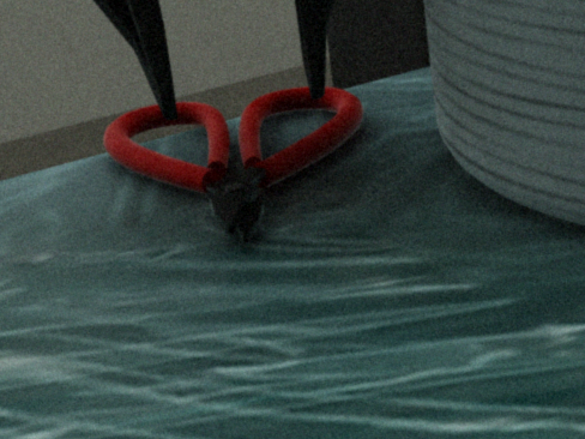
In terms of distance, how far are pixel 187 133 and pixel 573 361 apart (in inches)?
10.01

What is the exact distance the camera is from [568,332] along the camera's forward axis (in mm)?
567

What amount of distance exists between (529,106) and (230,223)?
8.4cm

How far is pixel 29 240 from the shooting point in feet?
2.26

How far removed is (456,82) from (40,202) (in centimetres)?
13.2

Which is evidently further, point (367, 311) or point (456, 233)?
point (456, 233)

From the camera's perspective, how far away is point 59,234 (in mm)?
690

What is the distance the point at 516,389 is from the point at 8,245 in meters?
0.20

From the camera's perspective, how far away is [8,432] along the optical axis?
549 mm

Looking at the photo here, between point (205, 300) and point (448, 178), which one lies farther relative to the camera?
point (448, 178)

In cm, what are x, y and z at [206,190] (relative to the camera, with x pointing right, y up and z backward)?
(-2.4, 0.8, -70.4)

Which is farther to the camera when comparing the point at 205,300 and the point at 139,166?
the point at 139,166

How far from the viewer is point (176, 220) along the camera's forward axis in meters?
0.69

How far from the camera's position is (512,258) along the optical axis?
2.044 ft

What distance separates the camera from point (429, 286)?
0.61 meters

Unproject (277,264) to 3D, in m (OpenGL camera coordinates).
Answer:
(-0.004, -0.011, -0.641)

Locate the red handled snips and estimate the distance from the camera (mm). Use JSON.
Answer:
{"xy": [230, 206], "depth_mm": 670}

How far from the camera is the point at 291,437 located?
0.53 metres
